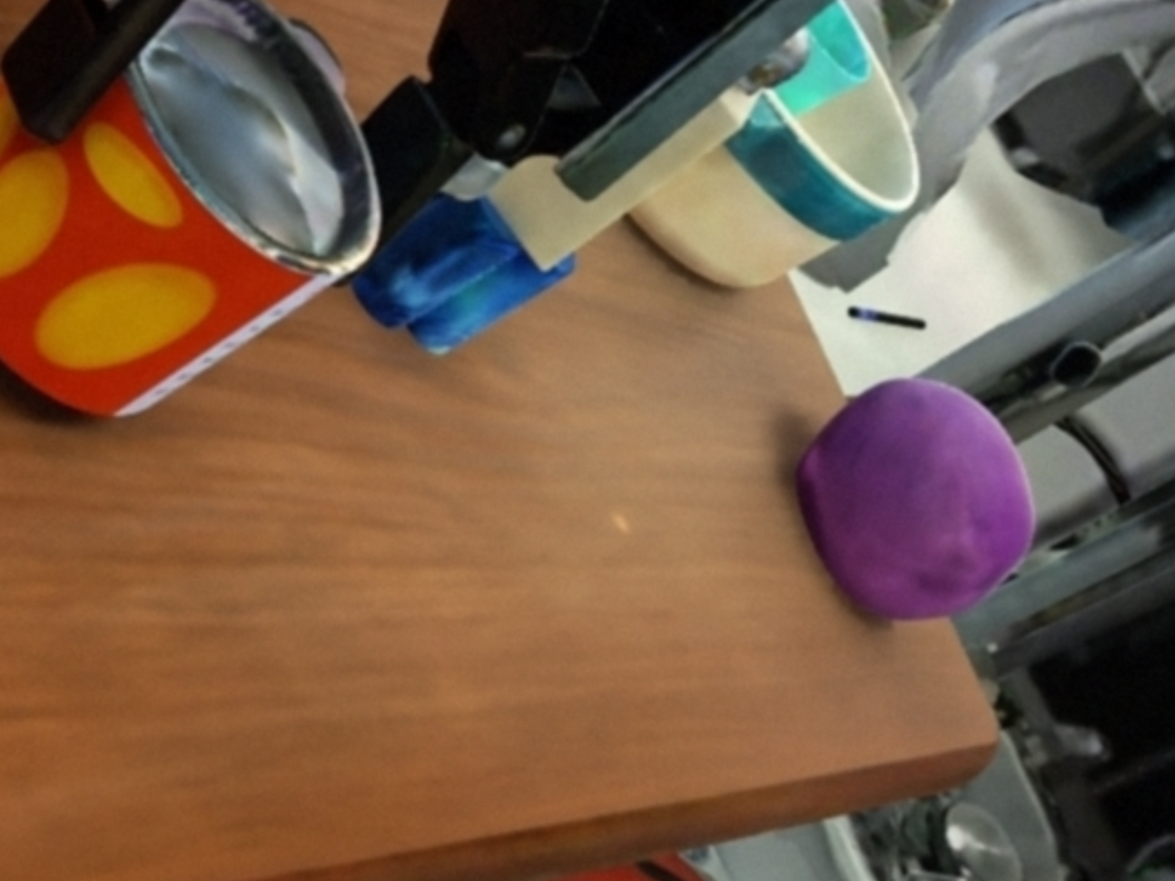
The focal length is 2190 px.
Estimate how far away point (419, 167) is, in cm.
39.5
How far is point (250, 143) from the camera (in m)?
0.39
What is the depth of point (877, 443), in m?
0.63
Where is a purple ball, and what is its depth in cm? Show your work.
Pixel: (964, 515)
Opposite edges: (850, 402), (982, 600)
Span in pixels = √((982 - 850)² + (600 - 402)²) = 238 px
Physical span ≈ 6.8 cm
Distance from the camera = focal length · physical span / span in pixels = 2190 · 6.8 / 238 = 62.6 cm
